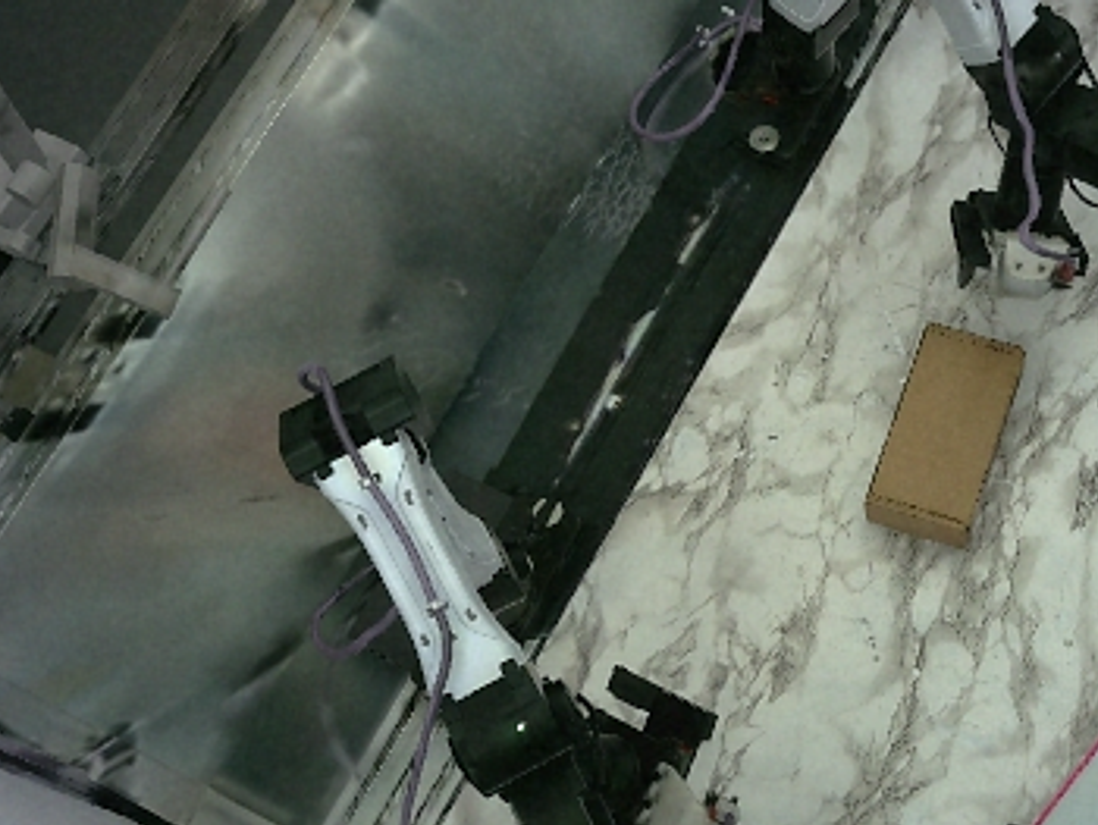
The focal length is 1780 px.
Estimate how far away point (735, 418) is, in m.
1.659
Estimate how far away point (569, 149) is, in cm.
178.4
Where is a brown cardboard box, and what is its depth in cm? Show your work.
Position in the image: (961, 390)
Edge pixels: (912, 535), (976, 336)
Apparent span = √((976 - 912)² + (535 - 336)²) = 209 px
True span ≈ 19.0 cm
Depth = focal length × true span / apparent span = 1780 × 19.0 / 209 = 161.8 cm
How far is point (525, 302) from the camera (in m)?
1.726
